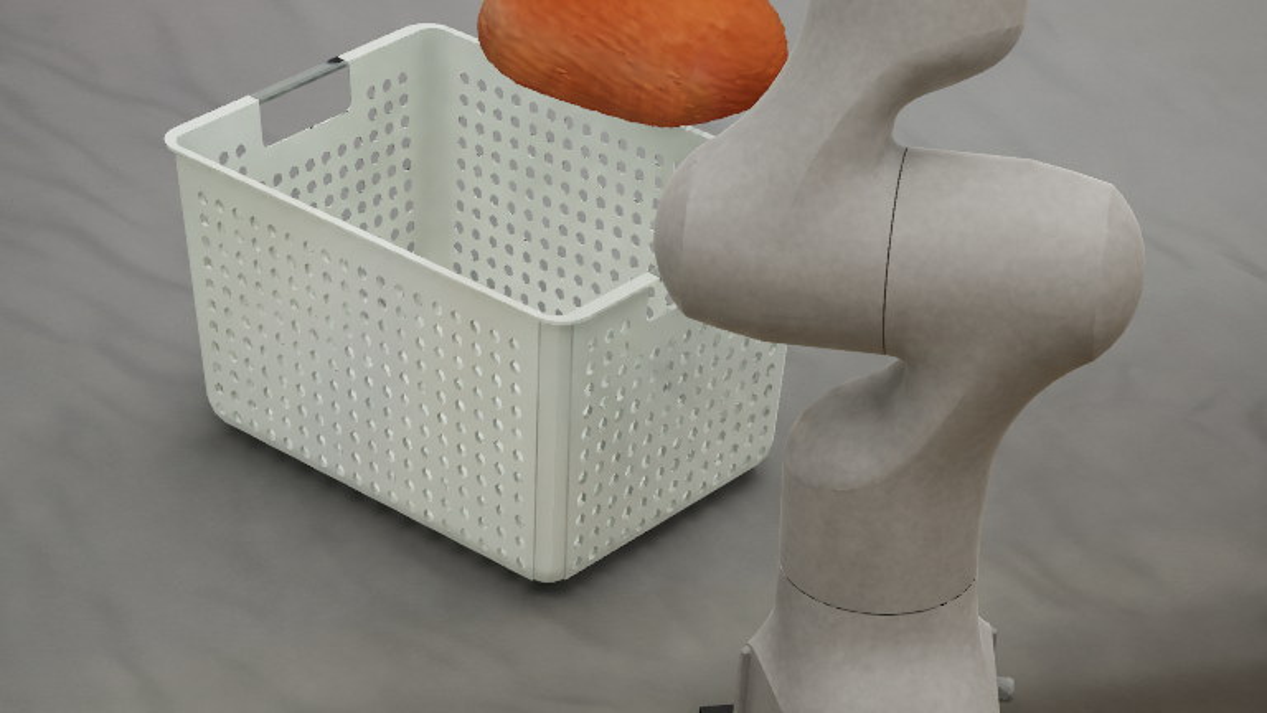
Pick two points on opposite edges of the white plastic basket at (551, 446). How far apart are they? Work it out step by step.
Physical size ≈ 30.4 cm
Edges: (208, 399), (649, 246)
Size in pixels = √((649 − 208)² + (399 − 246)²) = 467 px
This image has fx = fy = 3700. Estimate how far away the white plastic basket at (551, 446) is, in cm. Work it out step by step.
Distance from the camera = focal length × physical size / size in pixels = 3700 × 30.4 / 467 = 240.9 cm
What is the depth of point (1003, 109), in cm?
286.7
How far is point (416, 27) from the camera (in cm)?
247.6
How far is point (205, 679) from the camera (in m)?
2.181
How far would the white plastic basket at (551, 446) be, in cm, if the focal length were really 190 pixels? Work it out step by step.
Distance from the camera = focal length × physical size / size in pixels = 190 × 30.4 / 467 = 12.4 cm
